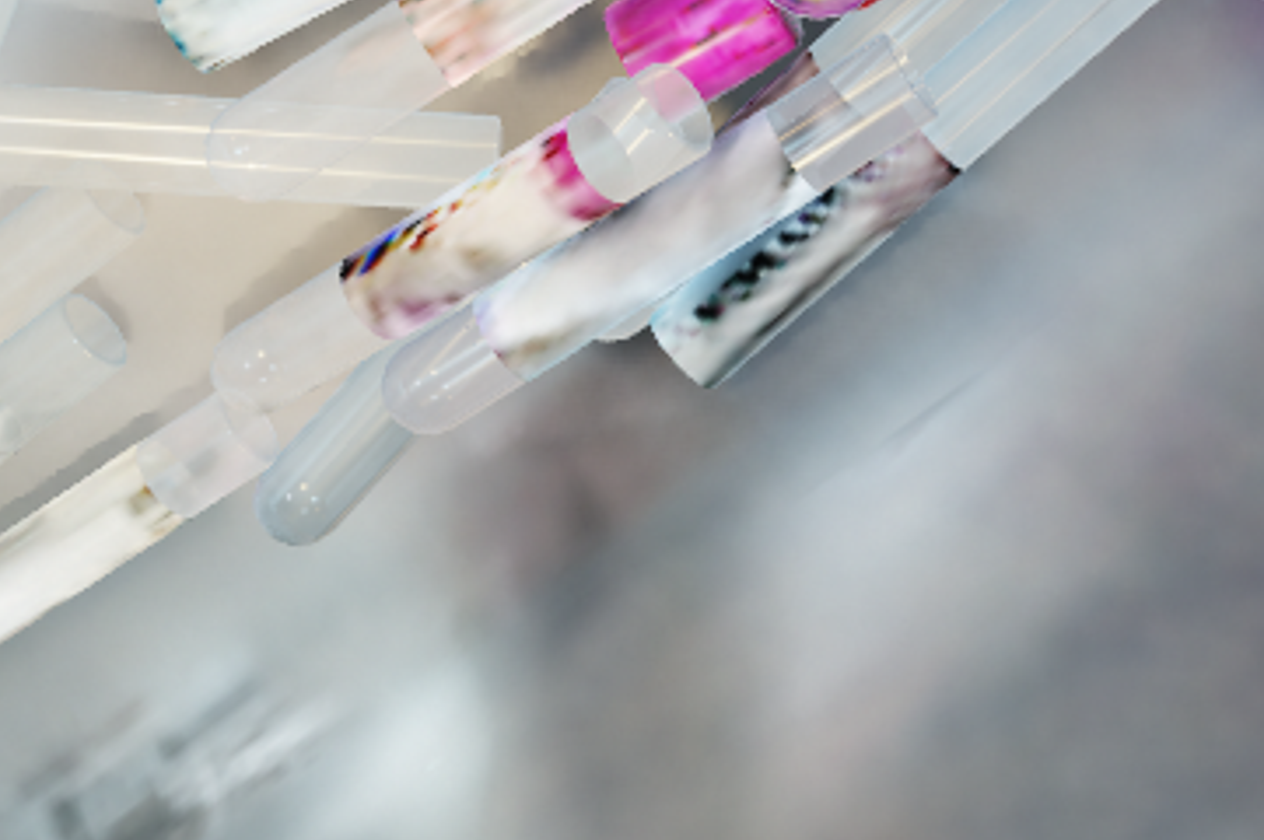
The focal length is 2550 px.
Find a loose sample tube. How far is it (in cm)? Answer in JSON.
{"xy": [737, 211], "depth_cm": 30.1}
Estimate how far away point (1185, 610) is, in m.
0.226
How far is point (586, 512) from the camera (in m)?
0.330
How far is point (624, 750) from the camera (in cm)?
28.1
